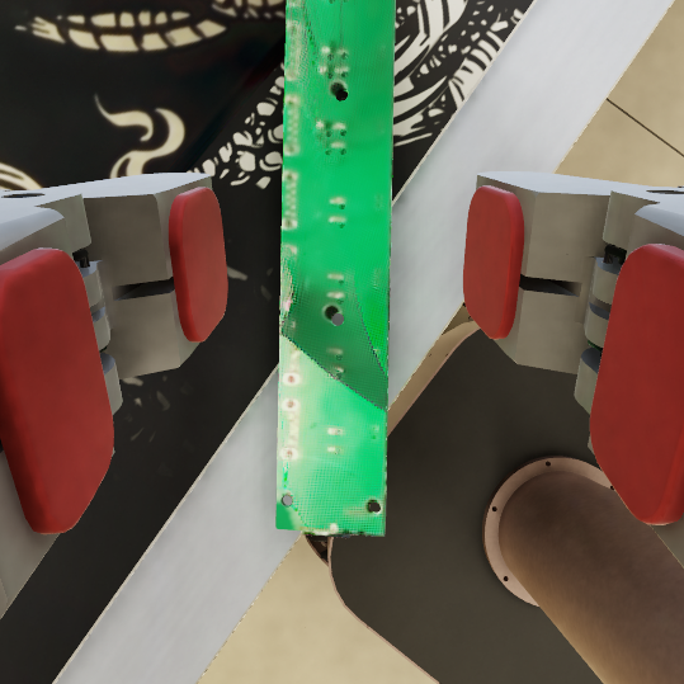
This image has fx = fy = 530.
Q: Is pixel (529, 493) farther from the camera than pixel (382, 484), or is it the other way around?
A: pixel (529, 493)
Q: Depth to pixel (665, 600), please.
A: 36.0 centimeters
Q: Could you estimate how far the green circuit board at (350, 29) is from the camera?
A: 14.2 centimeters
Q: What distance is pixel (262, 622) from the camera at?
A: 90.6 centimeters
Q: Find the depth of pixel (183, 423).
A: 15.6 centimeters
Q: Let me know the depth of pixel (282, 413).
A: 14.2 centimeters
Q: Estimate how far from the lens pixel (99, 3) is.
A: 15.9 centimeters
